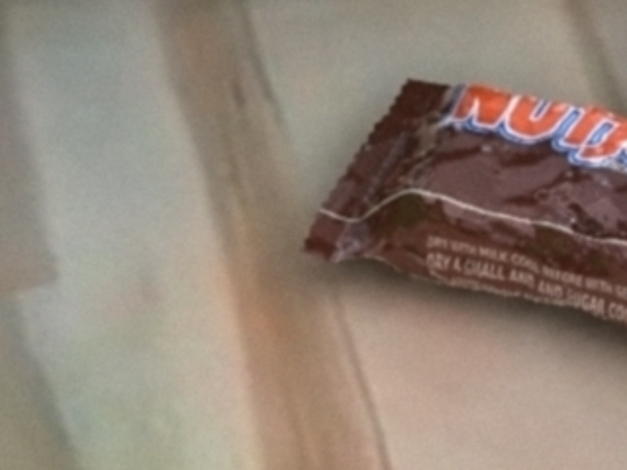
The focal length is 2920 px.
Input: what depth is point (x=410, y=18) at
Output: About 537 mm
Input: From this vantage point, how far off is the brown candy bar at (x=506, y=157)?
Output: About 479 mm
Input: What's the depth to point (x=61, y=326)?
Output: About 485 mm
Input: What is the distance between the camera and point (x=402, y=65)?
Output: About 527 mm
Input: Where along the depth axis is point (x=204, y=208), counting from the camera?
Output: About 503 mm
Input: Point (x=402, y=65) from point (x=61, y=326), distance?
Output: About 85 mm
